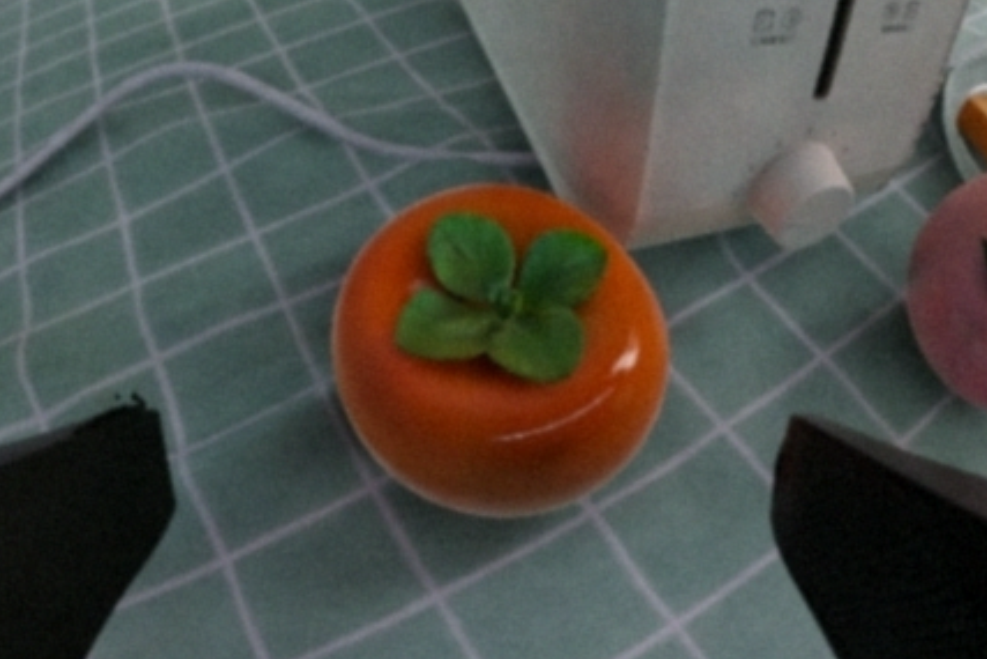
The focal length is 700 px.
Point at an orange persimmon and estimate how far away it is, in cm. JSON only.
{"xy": [486, 391], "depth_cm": 14.2}
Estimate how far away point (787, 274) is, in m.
0.235
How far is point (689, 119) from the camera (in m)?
0.169
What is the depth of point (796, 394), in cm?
20.3
